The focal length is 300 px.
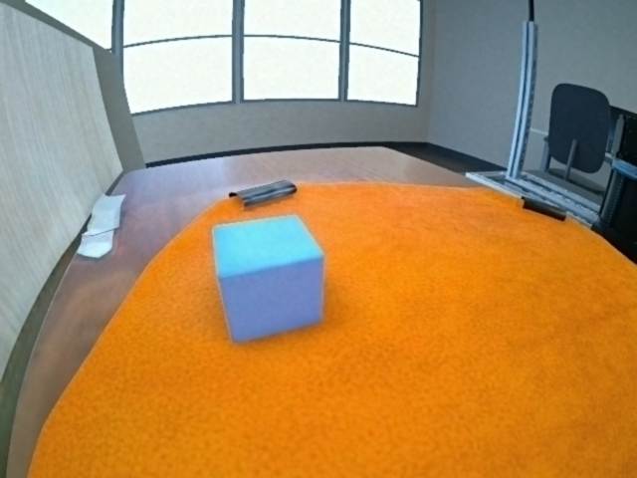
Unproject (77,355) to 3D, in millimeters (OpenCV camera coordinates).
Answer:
(-81, 39, 70)

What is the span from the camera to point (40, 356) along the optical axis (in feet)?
0.213

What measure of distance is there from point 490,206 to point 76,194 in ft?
0.969

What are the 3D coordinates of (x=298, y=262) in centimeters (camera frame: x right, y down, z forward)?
(-0.5, 0.6, 7.8)

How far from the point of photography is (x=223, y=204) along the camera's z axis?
6.70 inches

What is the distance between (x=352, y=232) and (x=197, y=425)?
0.377 feet

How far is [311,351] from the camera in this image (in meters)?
0.082

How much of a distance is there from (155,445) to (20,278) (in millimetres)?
93

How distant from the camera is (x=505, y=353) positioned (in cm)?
7.7

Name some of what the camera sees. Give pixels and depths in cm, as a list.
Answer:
- blue cube block (284,250): 8.1 cm

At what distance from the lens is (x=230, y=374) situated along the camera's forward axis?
2.85 inches

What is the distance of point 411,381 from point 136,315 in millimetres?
92

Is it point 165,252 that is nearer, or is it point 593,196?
point 165,252

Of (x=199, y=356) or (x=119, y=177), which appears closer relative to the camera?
(x=199, y=356)

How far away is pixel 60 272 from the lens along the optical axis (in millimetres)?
113

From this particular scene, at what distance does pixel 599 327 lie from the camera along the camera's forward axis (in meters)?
0.080

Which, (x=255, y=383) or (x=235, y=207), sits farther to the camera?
(x=235, y=207)

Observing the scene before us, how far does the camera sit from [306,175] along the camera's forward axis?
0.248 metres
